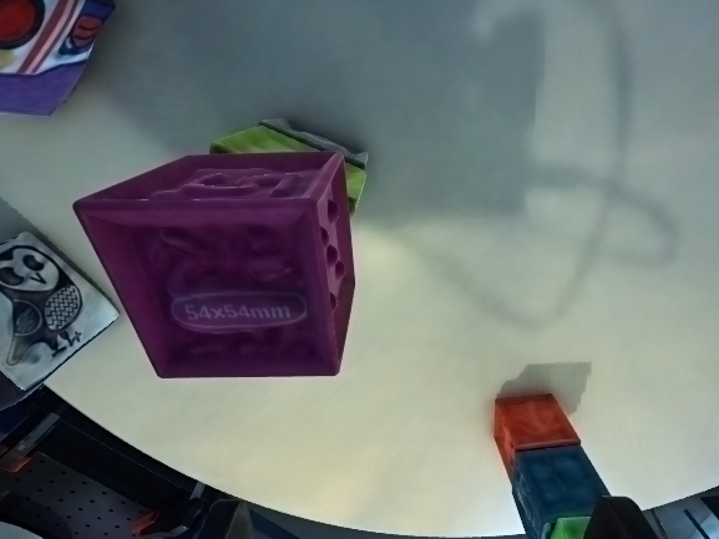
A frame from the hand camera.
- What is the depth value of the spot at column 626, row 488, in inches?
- Around 14.3 inches.
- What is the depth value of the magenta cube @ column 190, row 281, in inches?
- Around 3.7 inches.
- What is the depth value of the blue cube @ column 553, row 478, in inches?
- Around 9.4 inches.
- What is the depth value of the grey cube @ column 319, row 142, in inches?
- Around 7.8 inches.
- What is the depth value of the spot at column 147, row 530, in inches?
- Around 17.1 inches.
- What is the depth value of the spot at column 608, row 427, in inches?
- Around 12.7 inches.
